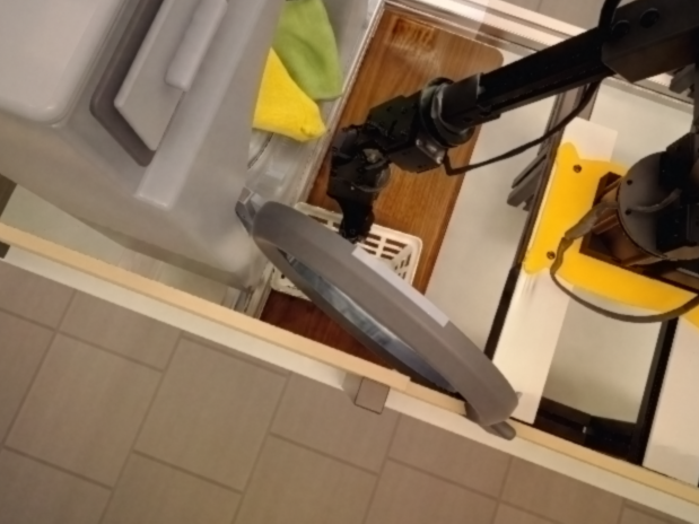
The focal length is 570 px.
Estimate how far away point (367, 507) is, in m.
1.441
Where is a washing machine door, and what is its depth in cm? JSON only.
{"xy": [416, 347], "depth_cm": 33.9}
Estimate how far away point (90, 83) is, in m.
0.218
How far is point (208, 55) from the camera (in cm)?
30.9
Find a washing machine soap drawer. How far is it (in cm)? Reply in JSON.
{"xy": [154, 67], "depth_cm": 24.6}
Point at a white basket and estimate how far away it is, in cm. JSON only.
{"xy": [416, 246], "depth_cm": 63.2}
